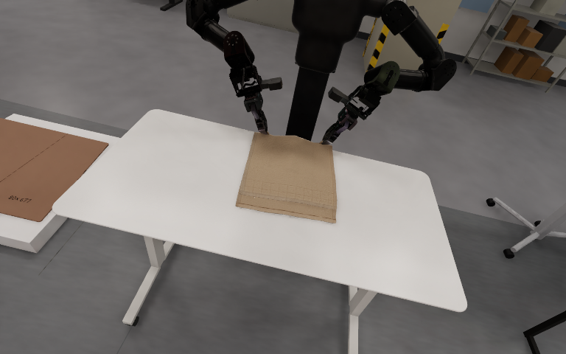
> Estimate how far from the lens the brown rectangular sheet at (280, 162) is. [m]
About 1.1 m.
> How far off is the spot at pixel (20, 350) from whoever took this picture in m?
It's roughly 1.2 m from the lens.
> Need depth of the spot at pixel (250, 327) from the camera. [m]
I'd say 1.4 m.
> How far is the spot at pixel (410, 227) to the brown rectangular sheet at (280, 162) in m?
It's about 0.5 m.
